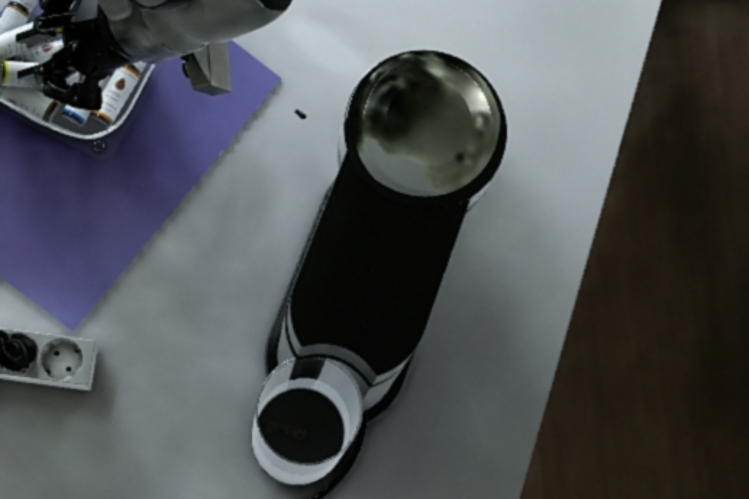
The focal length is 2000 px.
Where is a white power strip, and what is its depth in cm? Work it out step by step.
Pixel: (64, 372)
Opposite edges: (42, 384), (49, 335)
Size in the image = √((49 - 42)² + (384 - 335)²) = 49 px
Actual size ≈ 4.7 cm
Distance = focal length × actual size / size in the image = 2000 × 4.7 / 49 = 191.8 cm
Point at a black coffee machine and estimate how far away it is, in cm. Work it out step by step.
Pixel: (394, 138)
Opposite edges: (326, 357), (457, 56)
Size in the image = √((457 - 326)² + (357 - 56)²) = 328 px
Actual size ≈ 28.1 cm
Distance = focal length × actual size / size in the image = 2000 × 28.1 / 328 = 171.3 cm
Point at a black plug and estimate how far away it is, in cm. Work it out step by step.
Pixel: (10, 351)
Opposite edges: (18, 333), (18, 374)
Size in the image = 374 - 333 = 41 px
Actual size ≈ 3.8 cm
Distance = focal length × actual size / size in the image = 2000 × 3.8 / 41 = 185.4 cm
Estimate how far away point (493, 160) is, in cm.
171.7
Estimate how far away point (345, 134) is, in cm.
170.8
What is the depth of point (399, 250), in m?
1.696
